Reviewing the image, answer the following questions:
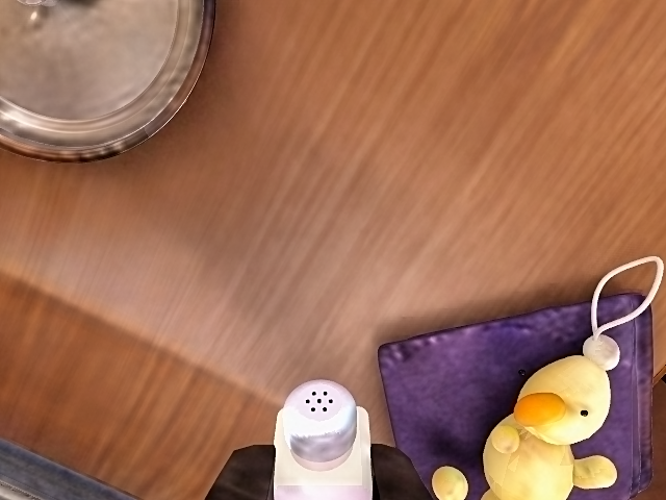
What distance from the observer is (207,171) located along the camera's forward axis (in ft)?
0.621

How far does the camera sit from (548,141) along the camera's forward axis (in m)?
0.182

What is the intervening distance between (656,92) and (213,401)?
21.6cm

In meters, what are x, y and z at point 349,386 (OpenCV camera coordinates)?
(0.007, 0.061, 0.216)

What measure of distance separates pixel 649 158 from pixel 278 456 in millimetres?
170

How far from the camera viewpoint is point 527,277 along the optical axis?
198mm

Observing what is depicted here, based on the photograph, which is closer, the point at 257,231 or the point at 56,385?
the point at 257,231

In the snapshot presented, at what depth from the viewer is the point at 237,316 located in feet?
0.681

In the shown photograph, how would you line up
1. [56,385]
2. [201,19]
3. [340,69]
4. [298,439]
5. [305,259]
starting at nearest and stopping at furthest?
[298,439]
[201,19]
[340,69]
[305,259]
[56,385]

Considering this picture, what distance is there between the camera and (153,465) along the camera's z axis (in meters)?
0.232

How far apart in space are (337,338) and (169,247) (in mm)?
80

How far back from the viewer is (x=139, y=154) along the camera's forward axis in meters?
0.188

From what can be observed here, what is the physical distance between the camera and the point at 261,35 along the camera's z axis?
17.4 centimetres

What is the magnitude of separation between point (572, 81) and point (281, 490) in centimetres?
16.7

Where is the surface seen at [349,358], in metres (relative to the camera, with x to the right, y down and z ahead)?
(0.007, 0.047, 0.212)

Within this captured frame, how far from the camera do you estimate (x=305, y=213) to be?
0.193 m

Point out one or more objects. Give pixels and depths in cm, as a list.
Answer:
- silver pan [23,145]: 16.3 cm
- yellow duck [551,402]: 16.9 cm

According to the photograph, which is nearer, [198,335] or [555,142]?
[555,142]
